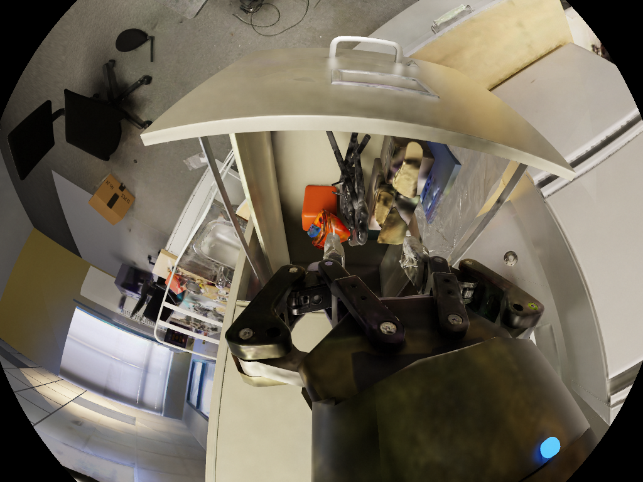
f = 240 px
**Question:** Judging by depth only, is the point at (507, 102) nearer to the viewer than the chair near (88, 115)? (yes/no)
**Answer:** yes

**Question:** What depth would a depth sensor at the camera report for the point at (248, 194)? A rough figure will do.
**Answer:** approximately 13 in

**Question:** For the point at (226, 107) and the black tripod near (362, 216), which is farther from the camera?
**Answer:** the black tripod near (362, 216)

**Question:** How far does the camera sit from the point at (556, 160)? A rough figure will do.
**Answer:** approximately 5 in

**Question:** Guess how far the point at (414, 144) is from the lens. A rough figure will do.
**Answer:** approximately 12 in

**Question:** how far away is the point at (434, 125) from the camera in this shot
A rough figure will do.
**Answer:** approximately 5 in

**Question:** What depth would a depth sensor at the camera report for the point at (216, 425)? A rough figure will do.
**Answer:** approximately 9 in

